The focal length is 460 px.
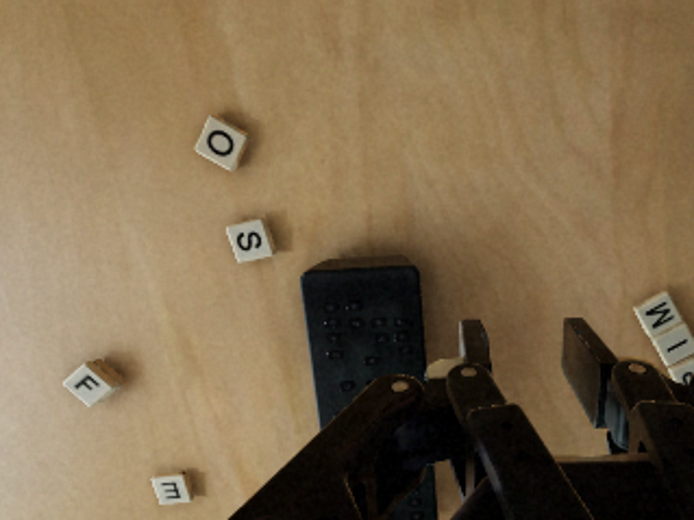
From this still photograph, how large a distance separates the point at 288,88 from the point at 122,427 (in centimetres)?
20.5

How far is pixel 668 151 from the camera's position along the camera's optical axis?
18.2cm

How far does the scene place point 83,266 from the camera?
0.259m

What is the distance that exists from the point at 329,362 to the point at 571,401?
13.1cm

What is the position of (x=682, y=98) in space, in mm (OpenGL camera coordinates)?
(152, 73, -175)

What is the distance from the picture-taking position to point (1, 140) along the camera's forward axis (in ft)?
0.813

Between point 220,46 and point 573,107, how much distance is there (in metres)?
0.158

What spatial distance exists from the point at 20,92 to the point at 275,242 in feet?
0.414

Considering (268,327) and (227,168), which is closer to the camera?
(227,168)

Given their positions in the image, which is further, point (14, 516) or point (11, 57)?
point (14, 516)

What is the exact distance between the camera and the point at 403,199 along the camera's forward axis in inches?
8.49

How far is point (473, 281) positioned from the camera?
0.721 ft

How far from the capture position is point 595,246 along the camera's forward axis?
202 millimetres

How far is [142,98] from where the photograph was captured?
0.748ft

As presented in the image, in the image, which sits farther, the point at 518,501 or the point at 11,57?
the point at 11,57

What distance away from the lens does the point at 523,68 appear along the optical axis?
18.7cm

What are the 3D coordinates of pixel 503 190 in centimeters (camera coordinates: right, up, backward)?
(7.7, 3.3, -20.4)
